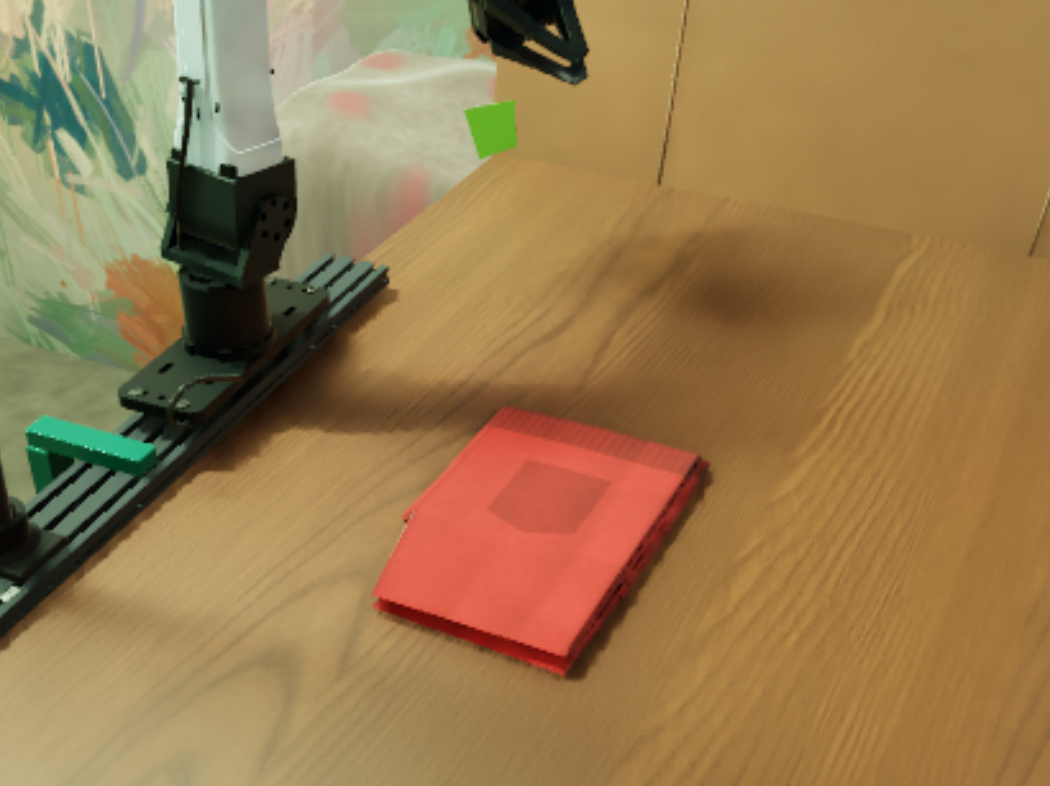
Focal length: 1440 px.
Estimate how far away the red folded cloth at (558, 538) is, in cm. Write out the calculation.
Physical size ≈ 16.3 cm
Endpoints: (425, 491), (642, 569)
Apparent size = √((642 − 425)² + (569 − 491)²) = 231 px
Distance = focal length × physical size ÷ apparent size = 1440 × 16.3 ÷ 231 = 101.6 cm
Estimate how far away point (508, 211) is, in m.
1.414
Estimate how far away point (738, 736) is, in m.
0.829
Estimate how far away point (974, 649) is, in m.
0.897
